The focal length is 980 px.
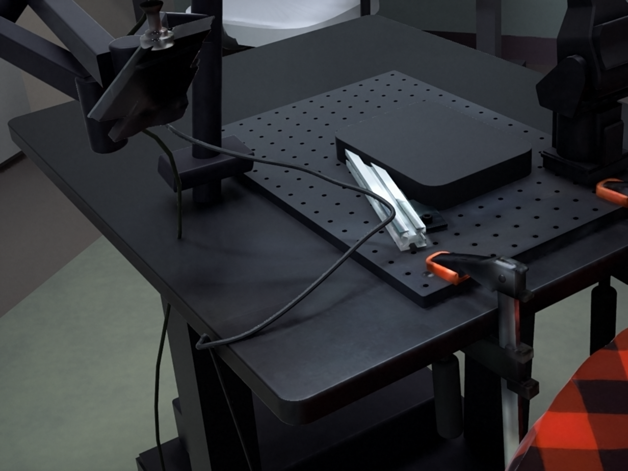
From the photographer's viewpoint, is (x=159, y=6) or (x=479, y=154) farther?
(x=479, y=154)

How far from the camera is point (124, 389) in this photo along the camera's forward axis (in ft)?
6.756

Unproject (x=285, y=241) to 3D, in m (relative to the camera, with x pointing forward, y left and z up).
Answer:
(0.962, 0.028, -0.006)

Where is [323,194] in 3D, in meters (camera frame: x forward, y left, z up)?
(1.014, -0.010, 0.042)

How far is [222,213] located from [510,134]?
31.4 centimetres

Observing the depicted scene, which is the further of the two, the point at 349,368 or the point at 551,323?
the point at 551,323

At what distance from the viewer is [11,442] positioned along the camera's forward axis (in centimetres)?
194.3

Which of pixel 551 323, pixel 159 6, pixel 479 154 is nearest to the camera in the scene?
pixel 159 6

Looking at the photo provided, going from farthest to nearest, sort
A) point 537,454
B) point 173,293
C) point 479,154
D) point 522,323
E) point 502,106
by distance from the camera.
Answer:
point 522,323
point 502,106
point 479,154
point 173,293
point 537,454

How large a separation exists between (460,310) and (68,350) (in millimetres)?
1542

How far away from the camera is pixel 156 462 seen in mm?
1657

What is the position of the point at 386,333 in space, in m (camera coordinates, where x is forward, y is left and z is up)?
(0.812, -0.060, -0.081)

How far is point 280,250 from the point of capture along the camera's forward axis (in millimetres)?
947

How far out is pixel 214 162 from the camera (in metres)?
1.021

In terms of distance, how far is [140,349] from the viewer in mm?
2181

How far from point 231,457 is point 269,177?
1.359 ft

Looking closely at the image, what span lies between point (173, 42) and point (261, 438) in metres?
1.051

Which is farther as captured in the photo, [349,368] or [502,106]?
[502,106]

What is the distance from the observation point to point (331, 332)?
32.30 inches

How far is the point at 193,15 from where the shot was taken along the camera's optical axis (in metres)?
0.943

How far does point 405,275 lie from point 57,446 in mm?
1265

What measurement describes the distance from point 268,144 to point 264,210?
0.458 feet

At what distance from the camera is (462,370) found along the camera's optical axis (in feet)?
6.586
